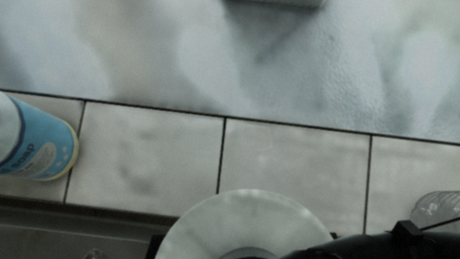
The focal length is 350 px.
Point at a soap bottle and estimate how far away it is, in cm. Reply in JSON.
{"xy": [32, 136], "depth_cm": 27.9}
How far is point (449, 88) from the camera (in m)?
0.373
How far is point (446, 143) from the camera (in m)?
0.370
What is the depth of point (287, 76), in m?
0.373
